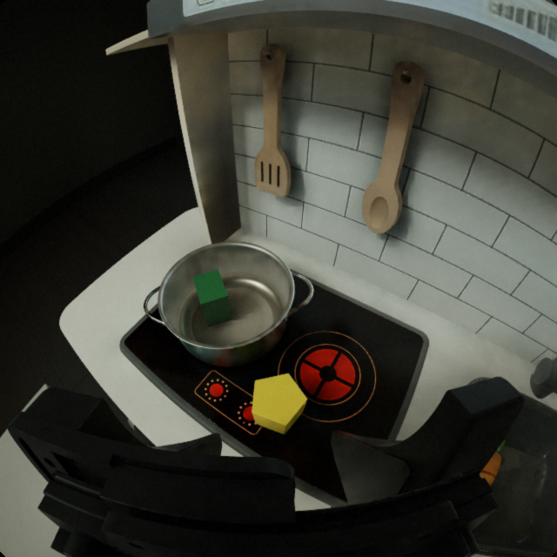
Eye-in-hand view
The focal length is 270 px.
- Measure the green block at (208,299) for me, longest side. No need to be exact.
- 5 cm
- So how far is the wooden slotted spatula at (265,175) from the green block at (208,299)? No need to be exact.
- 14 cm
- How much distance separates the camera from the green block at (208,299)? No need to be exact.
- 23 cm
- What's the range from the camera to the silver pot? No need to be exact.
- 29 cm
